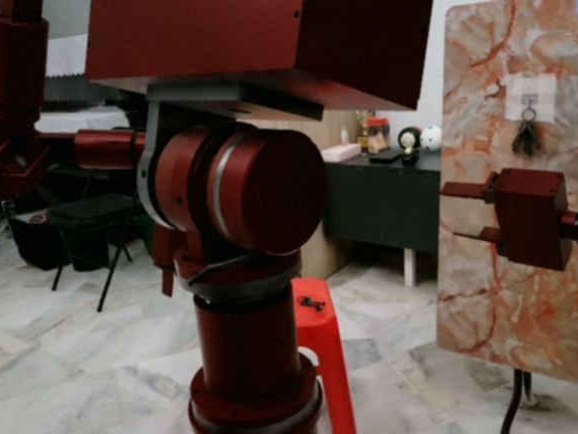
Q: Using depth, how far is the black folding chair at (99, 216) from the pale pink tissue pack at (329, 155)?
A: 1.07 metres.
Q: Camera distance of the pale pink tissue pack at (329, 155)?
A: 2.34 metres.
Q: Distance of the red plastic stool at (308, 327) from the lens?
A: 1.24 metres.
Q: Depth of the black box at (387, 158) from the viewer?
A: 2.22 metres.
